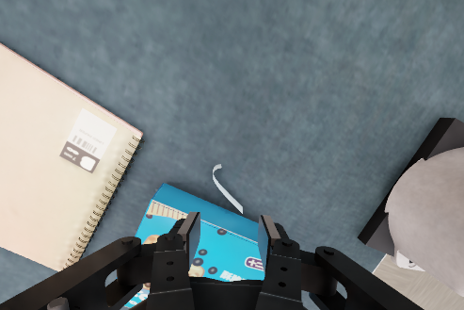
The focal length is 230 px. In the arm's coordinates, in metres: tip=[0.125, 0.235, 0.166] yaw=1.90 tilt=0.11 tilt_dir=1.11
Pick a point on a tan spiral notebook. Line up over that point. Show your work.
Tan spiral notebook: pixel (56, 180)
Where the gripper would land: (223, 176)
Error right in the picture ≈ -0.186 m
Error up in the picture ≈ -0.006 m
Picture right, in the arm's axes = (cos(yaw), sin(yaw)) = (cos(1.90), sin(1.90)) = (-0.323, 0.946)
Picture up, in the arm's axes = (-sin(yaw), cos(yaw)) = (-0.946, -0.323)
Move = error right · picture right + error up · picture up = -0.186 · (-0.323, 0.946) + (-0.006) · (-0.946, -0.323) = (0.066, -0.174) m
Goal = tip + move = (0.125, 0.235) + (0.066, -0.174) = (0.191, 0.061) m
Length of the move = √(0.066² + (-0.174)²) = 0.186 m
Lined up already (within 0.02 m)? 0.186 ≥ 0.02, so no
